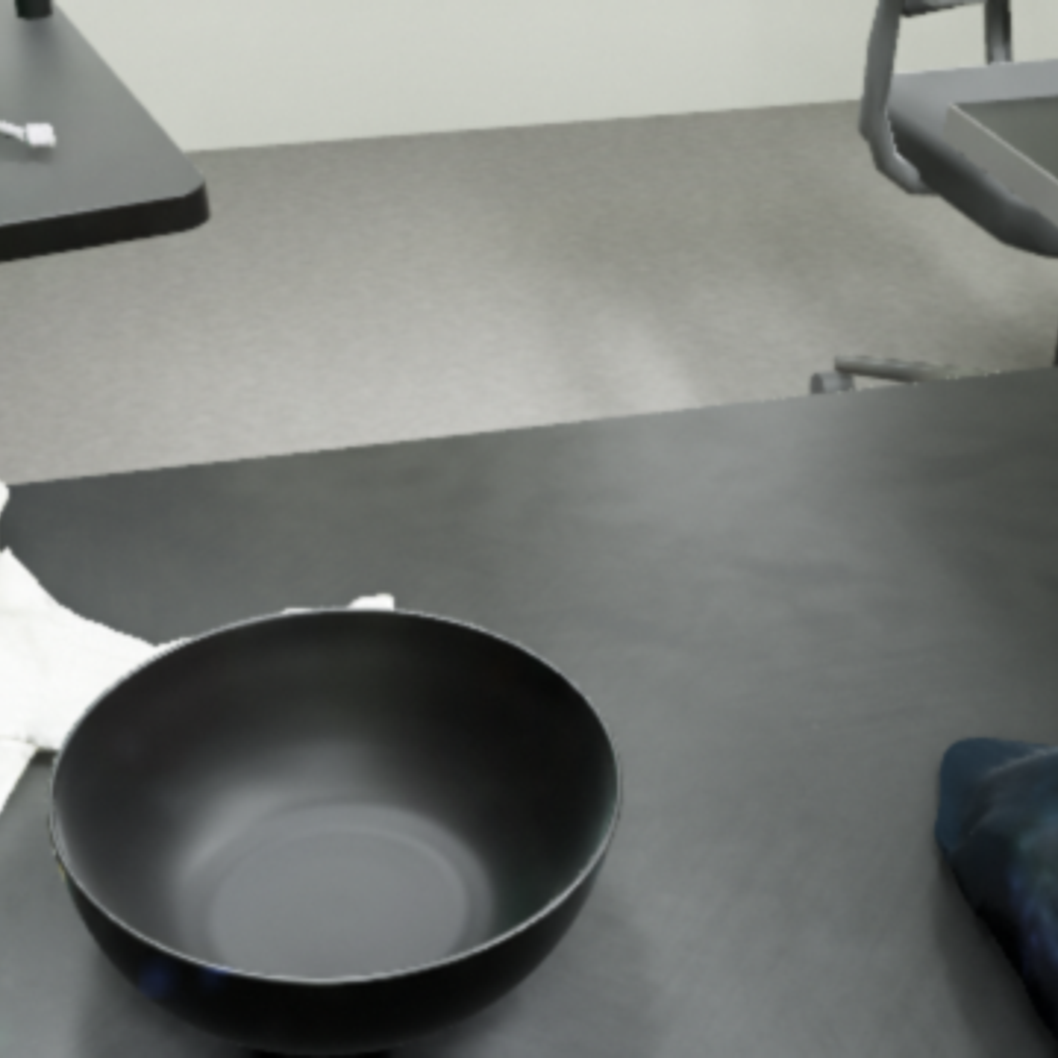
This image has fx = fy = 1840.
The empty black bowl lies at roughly 611mm from the camera.
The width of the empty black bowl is 172mm.
